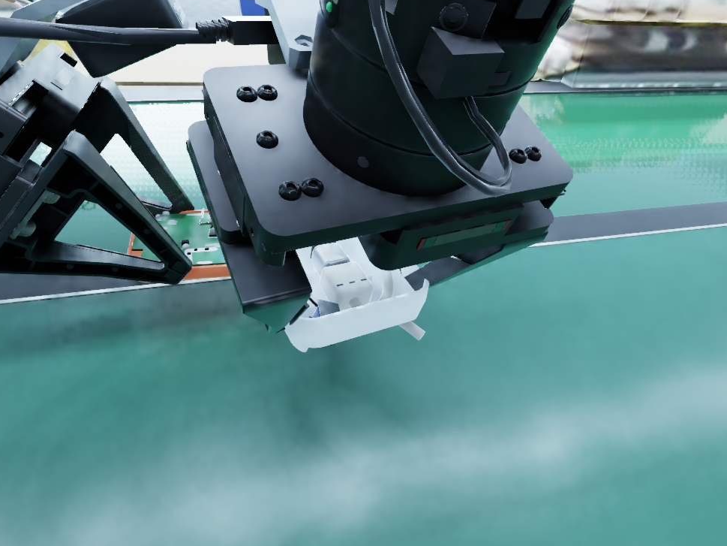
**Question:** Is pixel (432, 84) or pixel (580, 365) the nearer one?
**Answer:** I'd say pixel (432, 84).

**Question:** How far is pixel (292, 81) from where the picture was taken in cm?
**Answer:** About 15.5 cm.

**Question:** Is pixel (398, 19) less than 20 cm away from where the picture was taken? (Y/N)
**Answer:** Y.

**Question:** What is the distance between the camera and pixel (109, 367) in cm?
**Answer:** The camera is 24.9 cm from pixel (109, 367).

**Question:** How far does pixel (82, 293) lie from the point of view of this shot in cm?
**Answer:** Somewhere near 29.1 cm.

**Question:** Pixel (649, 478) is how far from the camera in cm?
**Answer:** Depth: 21.6 cm.

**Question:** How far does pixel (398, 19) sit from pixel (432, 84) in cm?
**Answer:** approx 1.4 cm

